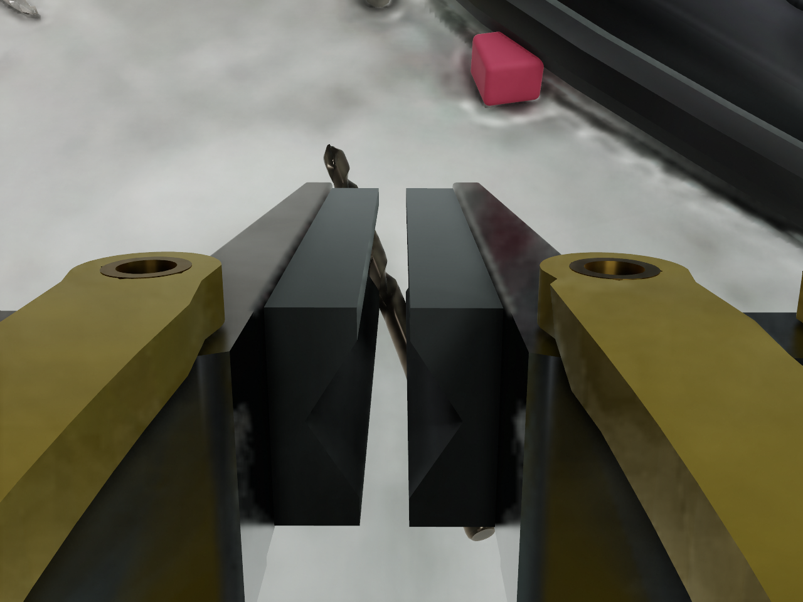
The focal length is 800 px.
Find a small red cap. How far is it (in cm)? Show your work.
Position in the image: (491, 51)
Opposite edges: (502, 33), (511, 102)
Size in pixels = √((511 - 502)² + (102 - 33)²) = 70 px
Physical size ≈ 2.1 cm
Depth = focal length × physical size / size in pixels = 800 × 2.1 / 70 = 24.0 cm
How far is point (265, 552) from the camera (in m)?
0.066
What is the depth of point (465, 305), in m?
0.065
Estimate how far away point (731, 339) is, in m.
0.040
